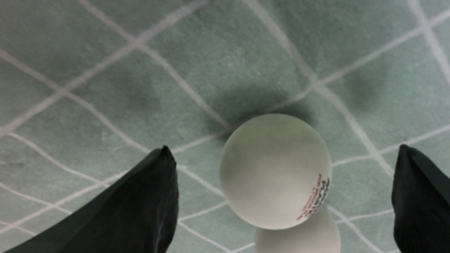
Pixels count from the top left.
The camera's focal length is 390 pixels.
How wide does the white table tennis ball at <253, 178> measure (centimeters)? It measures about 3.8 centimeters.
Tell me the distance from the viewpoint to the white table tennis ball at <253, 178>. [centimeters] I'd say 11.9 centimeters.
